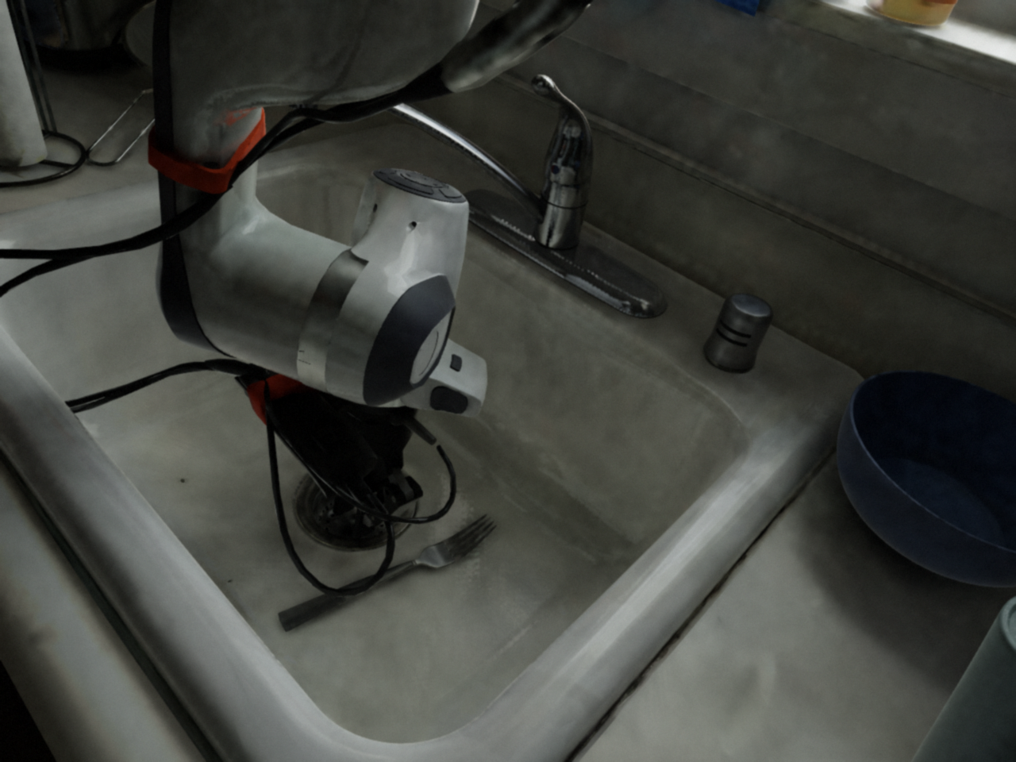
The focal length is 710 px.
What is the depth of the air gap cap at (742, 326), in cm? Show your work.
Real size ≈ 6.7 cm
Edges: (721, 369), (757, 296)
Apparent size = √((757 − 721)² + (369 − 296)²) = 81 px
Depth = focal length × real size / apparent size = 710 × 6.7 / 81 = 58.7 cm
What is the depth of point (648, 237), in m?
0.751
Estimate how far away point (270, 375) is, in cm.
54.9
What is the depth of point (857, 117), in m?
0.569
